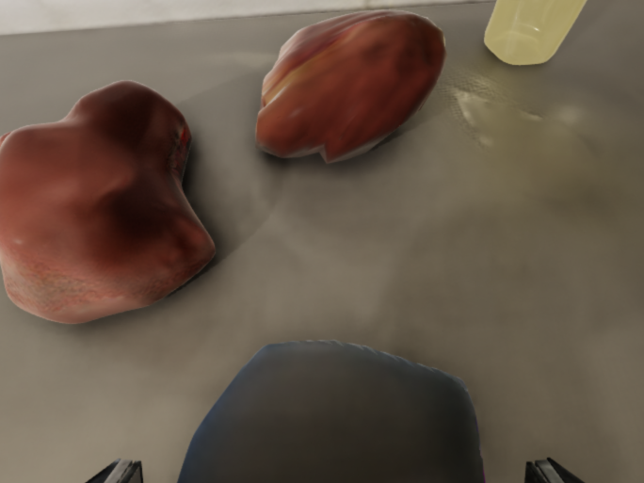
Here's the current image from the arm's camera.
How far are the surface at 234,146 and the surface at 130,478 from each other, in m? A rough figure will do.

0.16 m

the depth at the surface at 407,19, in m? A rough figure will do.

0.15 m

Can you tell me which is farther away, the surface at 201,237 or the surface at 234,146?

the surface at 234,146

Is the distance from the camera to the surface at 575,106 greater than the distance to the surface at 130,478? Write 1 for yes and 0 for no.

1

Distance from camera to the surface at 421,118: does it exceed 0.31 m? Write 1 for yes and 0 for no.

0

